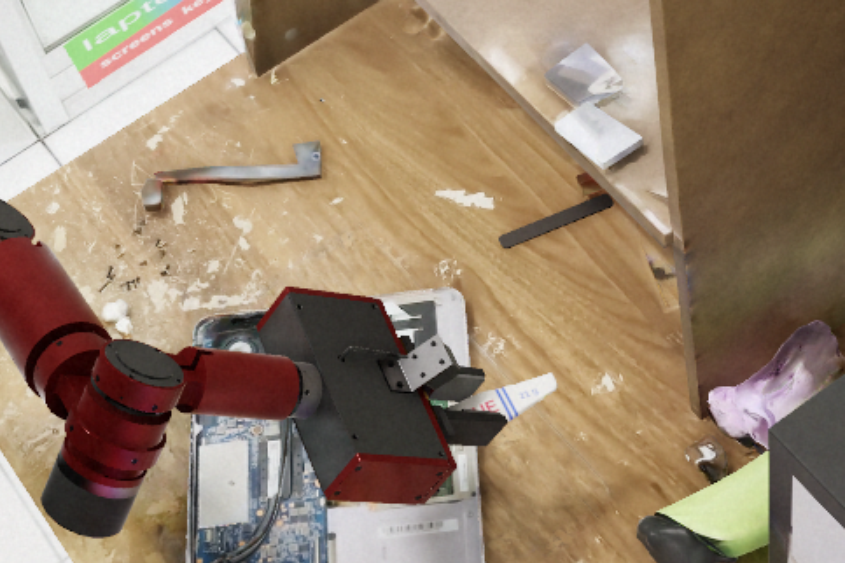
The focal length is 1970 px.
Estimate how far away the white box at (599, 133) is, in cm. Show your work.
Real size ≈ 3.3 cm
Edge pixels: (583, 153), (612, 118)
Size in pixels = sqrt((612 - 583)^2 + (153 - 118)^2) = 45 px
Depth = focal length * real size / size in pixels = 1970 * 3.3 / 45 = 144.5 cm
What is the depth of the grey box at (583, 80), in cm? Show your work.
Real size ≈ 4.0 cm
Edge pixels: (565, 98), (604, 61)
Size in pixels = sqrt((604 - 565)^2 + (98 - 61)^2) = 54 px
Depth = focal length * real size / size in pixels = 1970 * 4.0 / 54 = 145.9 cm
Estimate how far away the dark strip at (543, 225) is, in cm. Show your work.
Real size ≈ 9.8 cm
Edge pixels: (500, 243), (610, 199)
Size in pixels = sqrt((610 - 500)^2 + (243 - 199)^2) = 118 px
Depth = focal length * real size / size in pixels = 1970 * 9.8 / 118 = 163.6 cm
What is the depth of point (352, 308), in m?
1.361
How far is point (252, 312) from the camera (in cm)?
163.9
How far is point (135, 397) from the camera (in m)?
1.212
